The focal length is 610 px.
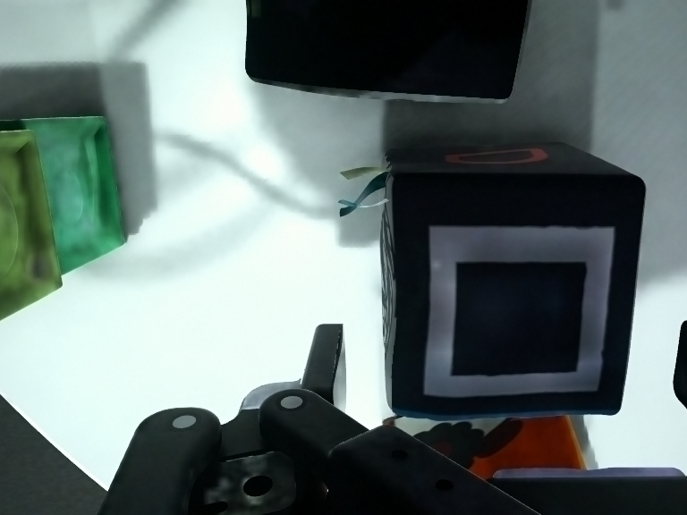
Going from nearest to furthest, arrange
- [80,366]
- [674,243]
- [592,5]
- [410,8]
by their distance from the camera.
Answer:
[410,8]
[592,5]
[674,243]
[80,366]

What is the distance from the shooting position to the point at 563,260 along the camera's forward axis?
176mm

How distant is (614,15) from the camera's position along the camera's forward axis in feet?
0.75

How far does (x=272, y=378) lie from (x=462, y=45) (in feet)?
0.58

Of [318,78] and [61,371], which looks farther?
[61,371]

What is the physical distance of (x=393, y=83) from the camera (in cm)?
16.7

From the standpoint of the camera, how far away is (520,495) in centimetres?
8.9

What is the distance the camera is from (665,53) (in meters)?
0.23

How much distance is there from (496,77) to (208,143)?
13.0 centimetres

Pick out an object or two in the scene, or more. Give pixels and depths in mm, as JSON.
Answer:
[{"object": "plush block", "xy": [529, 266], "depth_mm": 176}]

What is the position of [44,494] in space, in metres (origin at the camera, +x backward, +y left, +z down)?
(-1.218, 0.579, 0.460)

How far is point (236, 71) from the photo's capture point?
0.24 m

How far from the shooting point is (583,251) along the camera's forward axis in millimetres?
175

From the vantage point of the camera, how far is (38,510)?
123.0 cm

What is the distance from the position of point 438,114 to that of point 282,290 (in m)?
0.10

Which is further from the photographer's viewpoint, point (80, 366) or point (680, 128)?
point (80, 366)

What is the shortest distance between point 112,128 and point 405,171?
0.14m

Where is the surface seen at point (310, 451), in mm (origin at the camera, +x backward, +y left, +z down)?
(-99, 5, 31)
